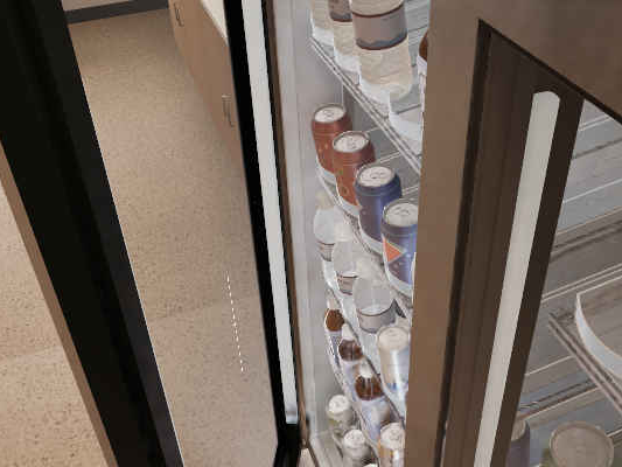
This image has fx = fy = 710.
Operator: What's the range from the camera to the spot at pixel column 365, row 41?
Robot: Maybe 84.7 centimeters.
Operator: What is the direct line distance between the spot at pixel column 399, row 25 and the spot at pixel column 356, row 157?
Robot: I'd say 25.2 centimeters.
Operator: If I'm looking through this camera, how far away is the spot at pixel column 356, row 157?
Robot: It's 104.8 centimeters away.
